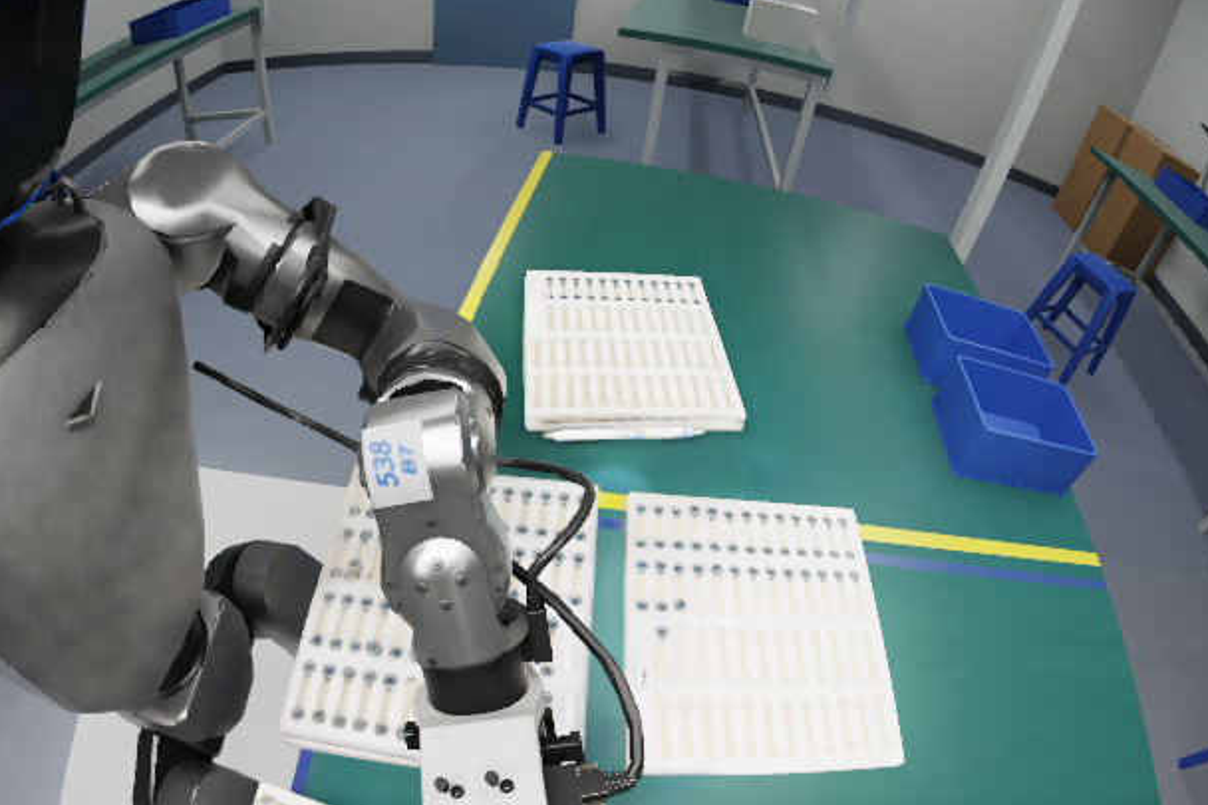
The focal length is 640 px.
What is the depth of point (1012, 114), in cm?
80.9
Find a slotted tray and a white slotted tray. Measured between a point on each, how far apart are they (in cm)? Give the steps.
Slotted tray: at (682, 372), depth: about 64.8 cm
White slotted tray: at (380, 629), depth: about 43.8 cm
Gap in the image plane: about 32.2 cm
Depth gap = 64.8 - 43.8 = 21.0 cm
Straight-line distance = sqrt(gap in the image plane^2 + depth gap^2) = sqrt(32.2^2 + 21.0^2) = 38.4 cm
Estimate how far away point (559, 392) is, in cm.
60.3
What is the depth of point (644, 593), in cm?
50.1
